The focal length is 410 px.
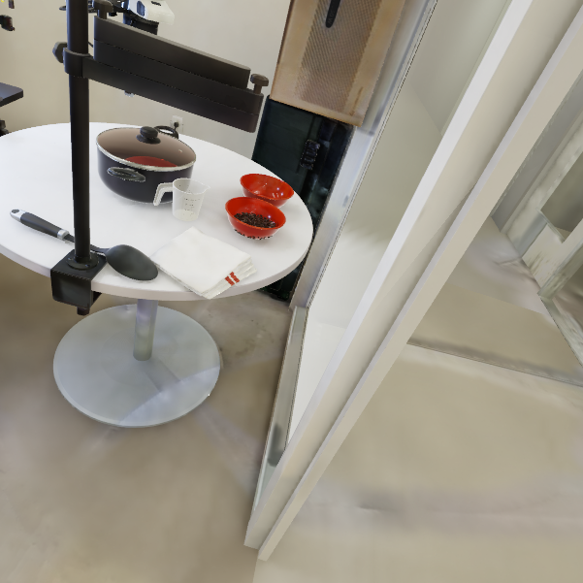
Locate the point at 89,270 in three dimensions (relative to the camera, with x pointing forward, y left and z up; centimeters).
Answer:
(79.5, 39.5, 4.2)

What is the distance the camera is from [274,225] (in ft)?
3.67

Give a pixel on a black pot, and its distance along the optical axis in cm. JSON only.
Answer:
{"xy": [146, 185], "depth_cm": 100.2}

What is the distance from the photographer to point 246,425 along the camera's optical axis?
1.48 meters

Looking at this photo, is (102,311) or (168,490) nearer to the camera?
(168,490)

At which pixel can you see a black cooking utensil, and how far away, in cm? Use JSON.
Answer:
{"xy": [136, 259], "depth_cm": 81.8}

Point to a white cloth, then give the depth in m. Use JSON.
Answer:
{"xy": [224, 263], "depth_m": 0.911}

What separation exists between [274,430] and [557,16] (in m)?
1.31

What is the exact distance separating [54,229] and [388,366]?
0.71 m

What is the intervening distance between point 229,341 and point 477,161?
141.3 centimetres

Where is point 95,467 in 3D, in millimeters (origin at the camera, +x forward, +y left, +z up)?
(1222, 587, -524)

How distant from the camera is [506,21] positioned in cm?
45.9

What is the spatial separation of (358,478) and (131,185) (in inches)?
46.97

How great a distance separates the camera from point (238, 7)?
1.95 meters

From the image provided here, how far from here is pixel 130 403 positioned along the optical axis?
1393mm

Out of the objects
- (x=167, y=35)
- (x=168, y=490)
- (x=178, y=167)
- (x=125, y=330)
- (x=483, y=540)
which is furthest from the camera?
(x=167, y=35)

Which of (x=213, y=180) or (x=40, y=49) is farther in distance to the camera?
(x=40, y=49)

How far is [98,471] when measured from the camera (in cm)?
121.4

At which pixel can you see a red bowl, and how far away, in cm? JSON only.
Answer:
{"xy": [275, 216], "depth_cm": 112.7}

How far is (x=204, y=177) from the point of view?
1.28 metres

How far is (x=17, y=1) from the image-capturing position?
2049 millimetres
